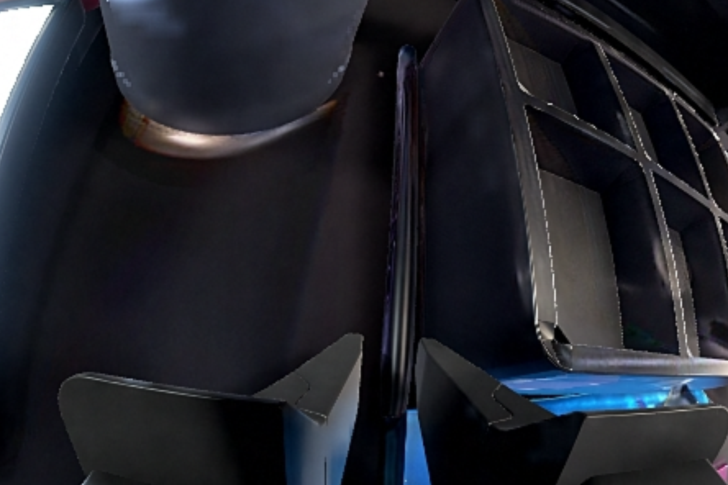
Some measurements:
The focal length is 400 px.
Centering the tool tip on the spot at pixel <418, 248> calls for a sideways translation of 1.2 cm right.
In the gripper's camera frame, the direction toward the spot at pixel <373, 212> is up.
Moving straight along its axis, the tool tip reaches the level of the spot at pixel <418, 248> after 4.3 cm.
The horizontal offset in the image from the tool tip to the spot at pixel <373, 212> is 0.5 cm left.
